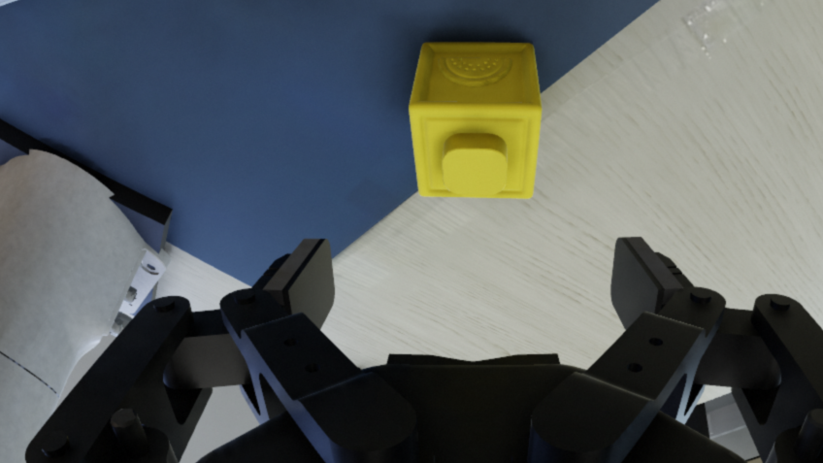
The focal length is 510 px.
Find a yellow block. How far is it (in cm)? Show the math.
Pixel: (477, 97)
Edges: (409, 118), (540, 121)
Size in the image = √((540 − 409)² + (121 − 118)²) = 131 px
Real size ≈ 5.1 cm
Depth = focal length × real size / size in the image = 510 × 5.1 / 131 = 19.9 cm
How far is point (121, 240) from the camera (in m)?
0.32
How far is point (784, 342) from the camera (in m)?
0.08
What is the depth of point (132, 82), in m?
0.26
